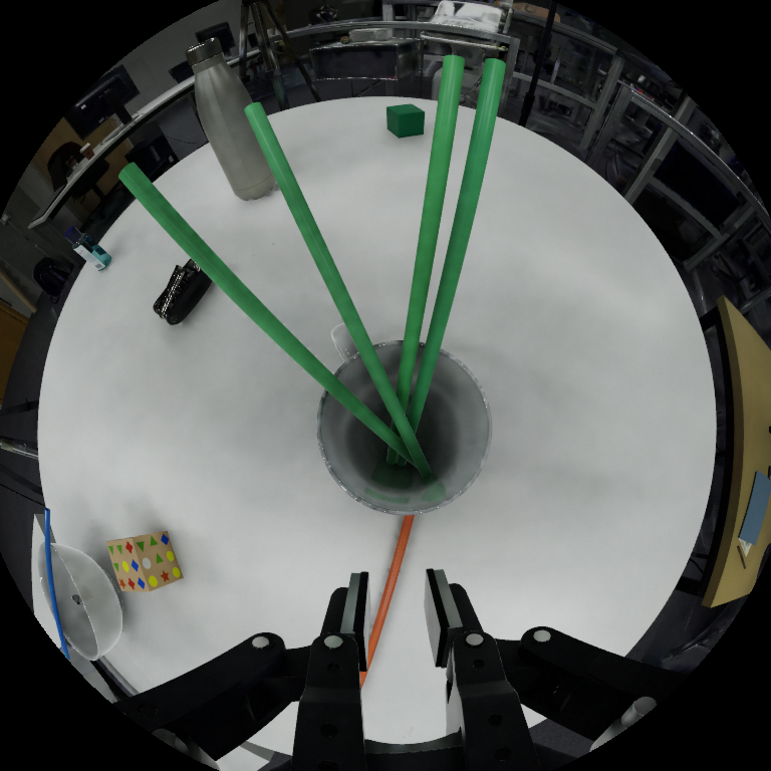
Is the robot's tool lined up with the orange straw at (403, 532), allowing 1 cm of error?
No
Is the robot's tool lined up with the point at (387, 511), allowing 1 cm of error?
No
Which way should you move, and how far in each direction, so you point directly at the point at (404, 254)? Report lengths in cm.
1.4 right / 23.2 up
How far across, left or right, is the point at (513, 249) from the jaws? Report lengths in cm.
14.3 right
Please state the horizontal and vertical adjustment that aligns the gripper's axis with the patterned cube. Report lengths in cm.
24.1 left / 7.8 down
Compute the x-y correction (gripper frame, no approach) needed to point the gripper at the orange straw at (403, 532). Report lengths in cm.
0.8 right / 2.8 down
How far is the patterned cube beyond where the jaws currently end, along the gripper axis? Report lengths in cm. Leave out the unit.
6.1
